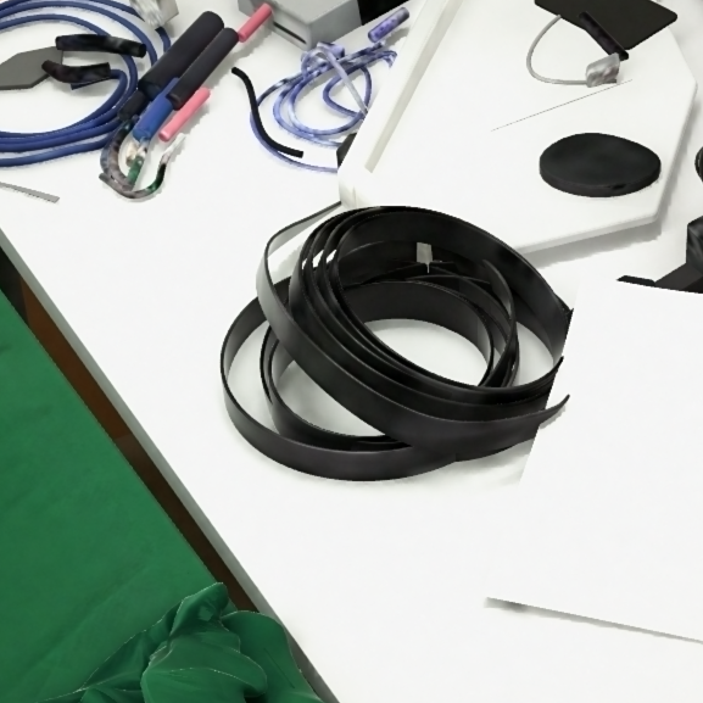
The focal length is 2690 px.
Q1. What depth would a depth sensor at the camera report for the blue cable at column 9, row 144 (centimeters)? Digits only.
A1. 205

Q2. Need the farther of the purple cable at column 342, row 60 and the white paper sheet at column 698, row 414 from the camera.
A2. purple cable

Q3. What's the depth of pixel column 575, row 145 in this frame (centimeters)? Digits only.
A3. 195

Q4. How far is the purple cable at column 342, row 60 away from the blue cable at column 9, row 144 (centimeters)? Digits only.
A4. 27

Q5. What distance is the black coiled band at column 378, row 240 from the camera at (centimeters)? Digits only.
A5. 184

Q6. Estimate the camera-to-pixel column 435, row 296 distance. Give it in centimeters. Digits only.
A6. 185

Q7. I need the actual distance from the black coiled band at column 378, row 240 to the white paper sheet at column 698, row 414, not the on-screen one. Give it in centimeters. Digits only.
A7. 26

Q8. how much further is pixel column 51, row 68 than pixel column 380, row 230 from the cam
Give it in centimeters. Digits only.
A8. 28

